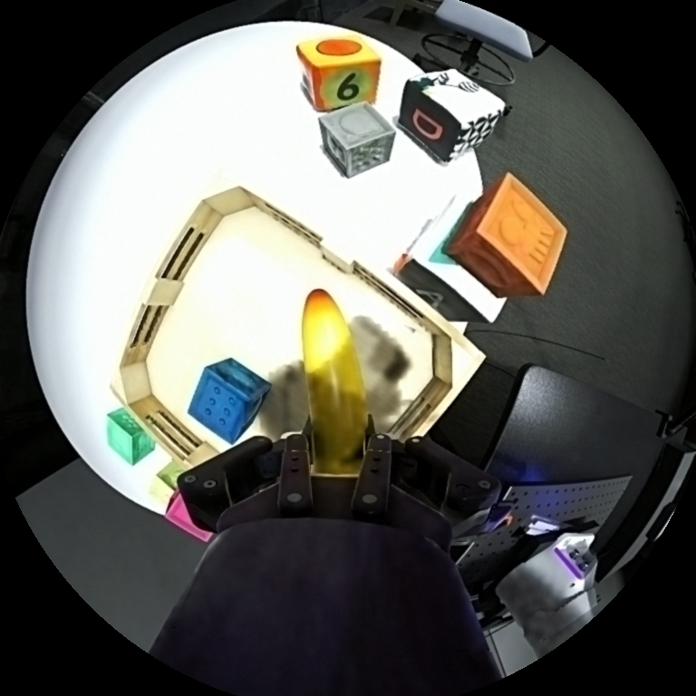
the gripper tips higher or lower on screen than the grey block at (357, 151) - lower
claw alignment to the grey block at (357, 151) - right 0.6in, up 9.3in
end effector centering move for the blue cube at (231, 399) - left 3.7in, up 0.4in
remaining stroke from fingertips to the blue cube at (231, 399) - 0.9in
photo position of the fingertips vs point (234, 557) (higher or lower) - higher
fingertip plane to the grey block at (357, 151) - 1.5in
